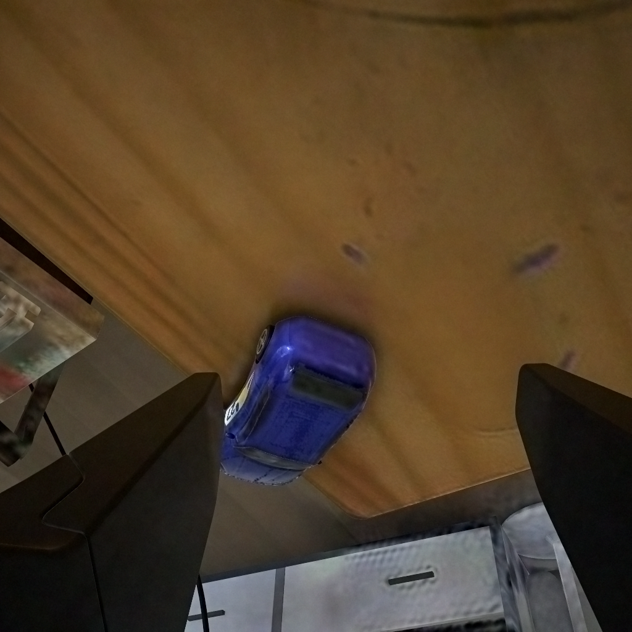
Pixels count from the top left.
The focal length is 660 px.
<question>Please report the distance between the lens and pixel (109, 99). In inches, please. Format: JSON</question>
<answer>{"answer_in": 5.6}</answer>
<question>Less than 10 inches from the camera: is that where the blue toy car located at (270, 436) is? Format: JSON</question>
<answer>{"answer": true}</answer>
<question>Pixel (68, 366) vs pixel (296, 17): how much deeper into the scene is the first in inches? Format: JSON</question>
<answer>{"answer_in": 58.5}</answer>
